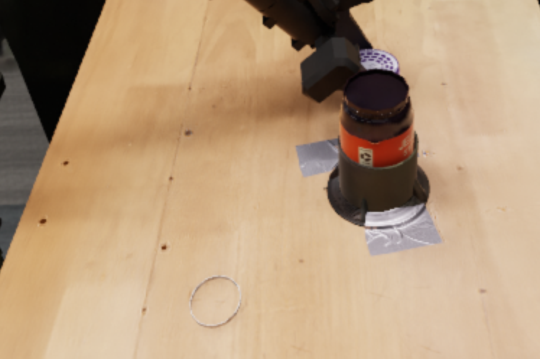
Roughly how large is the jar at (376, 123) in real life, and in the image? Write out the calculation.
Physical span ≈ 9.4 cm
Edges: (376, 67), (376, 167)
Span in the image = 167 - 67 = 100 px
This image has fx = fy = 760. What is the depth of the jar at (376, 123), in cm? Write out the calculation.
Distance from the camera = focal length * physical span / span in the image = 760 * 9.4 / 100 = 71.4 cm
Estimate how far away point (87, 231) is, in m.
0.745
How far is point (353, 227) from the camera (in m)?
0.743
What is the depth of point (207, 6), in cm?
104.0
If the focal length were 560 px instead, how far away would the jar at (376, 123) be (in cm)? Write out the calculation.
Distance from the camera = focal length * physical span / span in the image = 560 * 9.4 / 100 = 52.6 cm
